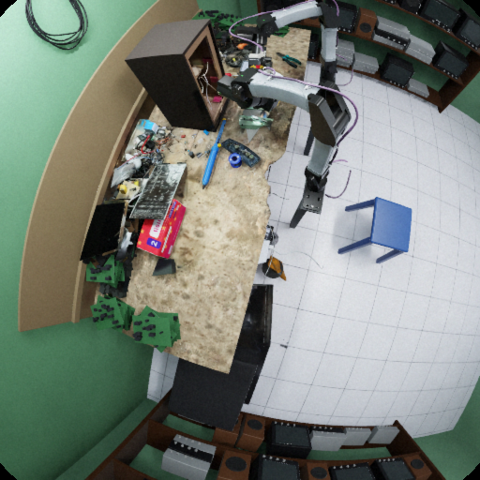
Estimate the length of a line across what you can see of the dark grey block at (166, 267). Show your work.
Real span: about 8.0 cm
Endpoints: (155, 267), (176, 267)
Apparent span = 176 - 155 = 21 px
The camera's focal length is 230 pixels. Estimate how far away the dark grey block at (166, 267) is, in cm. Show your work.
Distance = focal length * real span / apparent span = 230 * 8.0 / 21 = 87.6 cm
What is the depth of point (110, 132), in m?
0.747
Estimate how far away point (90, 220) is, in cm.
76.7
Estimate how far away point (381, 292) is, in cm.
150.3
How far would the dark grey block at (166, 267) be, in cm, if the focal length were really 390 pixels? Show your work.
Distance = focal length * real span / apparent span = 390 * 8.0 / 21 = 148.6 cm
